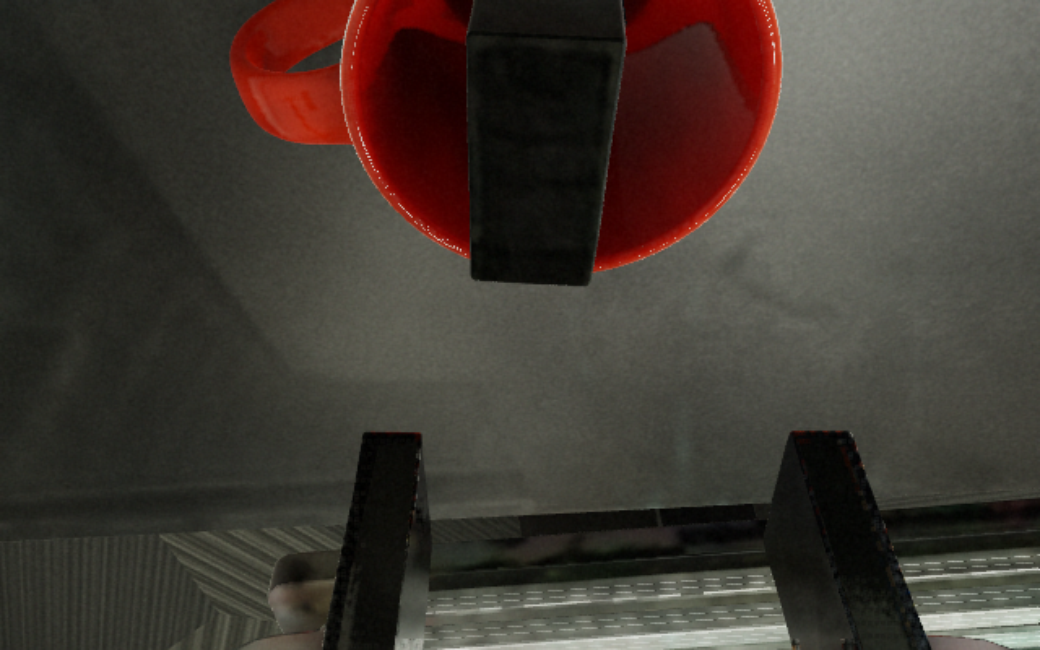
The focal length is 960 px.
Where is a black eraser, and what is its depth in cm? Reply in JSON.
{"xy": [527, 151], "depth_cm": 17.5}
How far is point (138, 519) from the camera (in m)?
0.45
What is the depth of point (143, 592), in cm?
189.9
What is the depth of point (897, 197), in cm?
34.3
